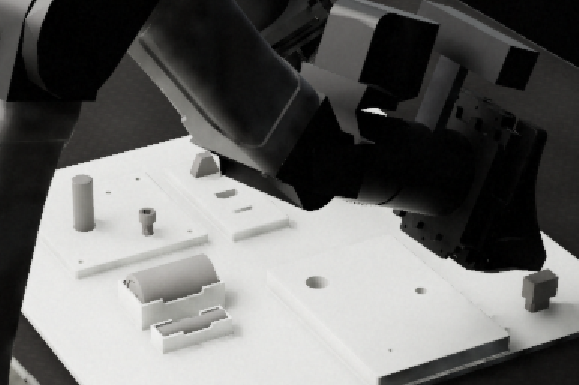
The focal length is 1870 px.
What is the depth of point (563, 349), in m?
1.280
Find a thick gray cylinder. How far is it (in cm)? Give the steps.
Location: (155, 288)
Edges: (132, 292), (214, 269)
Span in pixels = √((214 - 132)² + (292 - 269)²) = 85 px
True span ≈ 6.0 cm
Distance from the camera = focal length × true span / span in pixels = 1870 × 6.0 / 85 = 132.0 cm
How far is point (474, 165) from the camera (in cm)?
118.6
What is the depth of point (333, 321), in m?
1.286
